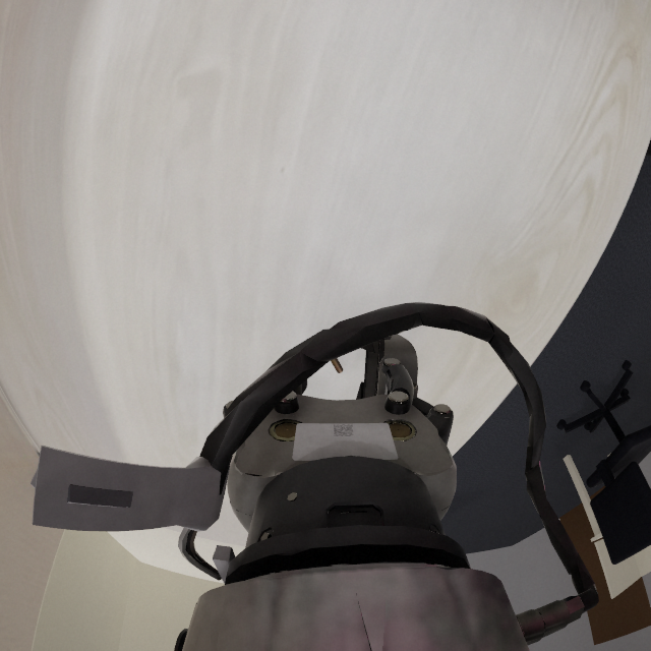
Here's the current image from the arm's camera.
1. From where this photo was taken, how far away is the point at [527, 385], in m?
0.080 m
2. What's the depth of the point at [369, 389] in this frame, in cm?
18.1 cm
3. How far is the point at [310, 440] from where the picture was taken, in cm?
10.0 cm
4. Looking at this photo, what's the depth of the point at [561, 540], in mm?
63 mm
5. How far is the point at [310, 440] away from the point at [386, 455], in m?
0.025 m
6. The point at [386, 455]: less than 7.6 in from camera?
yep
